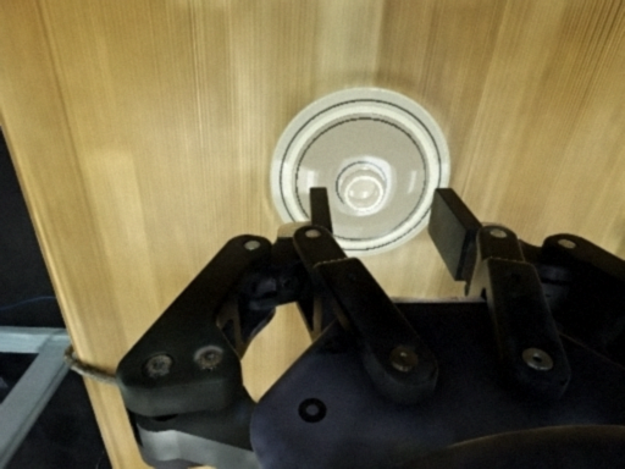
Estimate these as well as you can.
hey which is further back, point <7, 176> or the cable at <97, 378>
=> point <7, 176>
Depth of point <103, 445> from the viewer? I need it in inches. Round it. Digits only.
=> 61
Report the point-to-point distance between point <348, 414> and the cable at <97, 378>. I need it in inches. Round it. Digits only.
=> 11
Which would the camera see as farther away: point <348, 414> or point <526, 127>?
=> point <526, 127>
